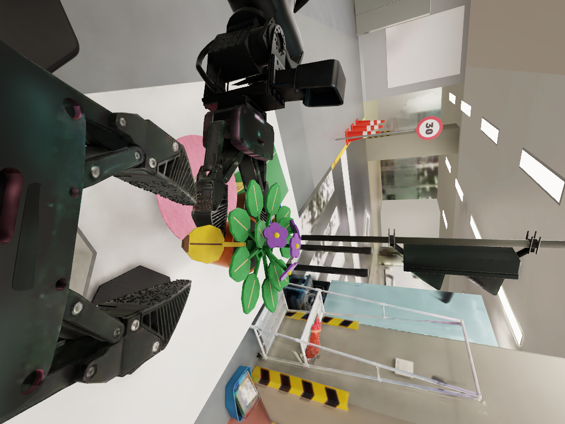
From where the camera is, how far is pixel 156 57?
136.1 cm

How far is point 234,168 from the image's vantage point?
293 millimetres

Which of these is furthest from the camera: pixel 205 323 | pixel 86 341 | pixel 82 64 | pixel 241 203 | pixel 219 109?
pixel 82 64

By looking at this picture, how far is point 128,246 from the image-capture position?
402 millimetres

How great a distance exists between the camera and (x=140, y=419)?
0.41 meters

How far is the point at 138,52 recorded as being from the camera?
1271 millimetres

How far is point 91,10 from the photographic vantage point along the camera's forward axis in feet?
3.54

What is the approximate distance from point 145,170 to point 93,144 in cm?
2.4

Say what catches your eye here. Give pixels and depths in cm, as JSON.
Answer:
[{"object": "leaf", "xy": [208, 250], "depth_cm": 23.9}, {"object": "potted plant", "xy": [241, 232], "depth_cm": 25.3}]

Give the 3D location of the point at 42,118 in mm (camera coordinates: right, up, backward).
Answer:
(-58, 22, -62)

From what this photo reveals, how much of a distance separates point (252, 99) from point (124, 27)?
4.444ft

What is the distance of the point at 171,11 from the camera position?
1453 millimetres

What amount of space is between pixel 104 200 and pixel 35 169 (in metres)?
0.37

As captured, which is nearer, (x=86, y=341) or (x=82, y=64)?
(x=86, y=341)

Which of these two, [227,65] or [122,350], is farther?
[227,65]

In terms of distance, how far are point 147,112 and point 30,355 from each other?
18.06 inches

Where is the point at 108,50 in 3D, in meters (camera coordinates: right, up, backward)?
(-0.769, 0.713, -1.140)

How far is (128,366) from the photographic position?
11.4 centimetres
